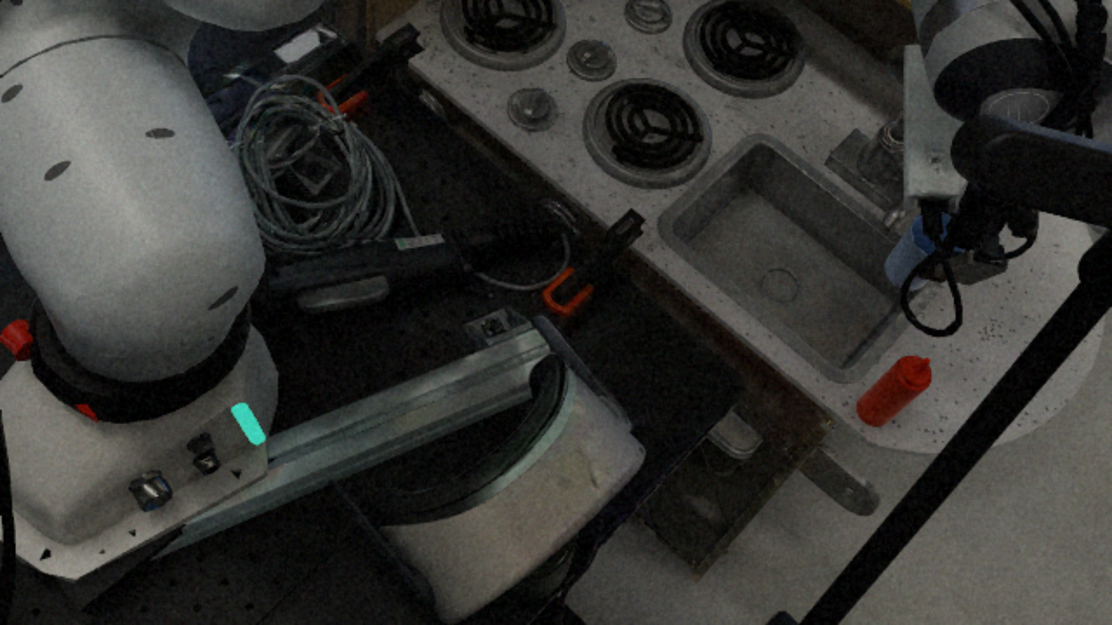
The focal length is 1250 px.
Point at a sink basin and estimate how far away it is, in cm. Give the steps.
Pixel: (753, 214)
Endpoints: (703, 174), (899, 336)
Size in the image = √((899 − 703)² + (336 − 174)²) = 254 px
Physical size ≈ 25.3 cm
Distance from the camera = focal length × physical size / size in the image = 1250 × 25.3 / 254 = 124.5 cm
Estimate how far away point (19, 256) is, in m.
0.552
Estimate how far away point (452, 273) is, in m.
0.997
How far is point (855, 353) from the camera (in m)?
1.284
